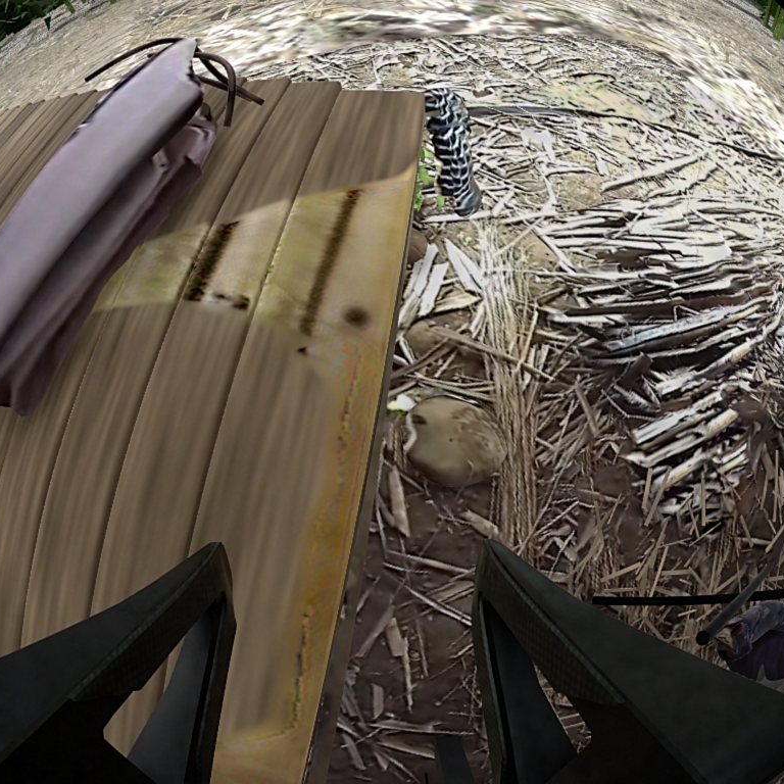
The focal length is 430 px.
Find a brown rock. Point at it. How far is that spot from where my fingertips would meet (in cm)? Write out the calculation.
Where the fingertips would meet: pixel (349, 568), depth: about 9.4 cm
Brown rock: pixel (444, 447), depth: about 67.7 cm
Ahead = object depth - fingertip depth = 67.7 - 9.4 = 58.3 cm
Right of the fingertips: about 15.6 cm
Down from the fingertips: about 4.9 cm
Distance = sqrt(ahead^2 + right^2 + down^2) = sqrt(58.3^2 + 15.6^2 + 4.9^2) = 60.5 cm
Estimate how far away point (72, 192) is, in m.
0.161
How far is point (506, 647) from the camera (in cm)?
7.6
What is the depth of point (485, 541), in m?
0.090
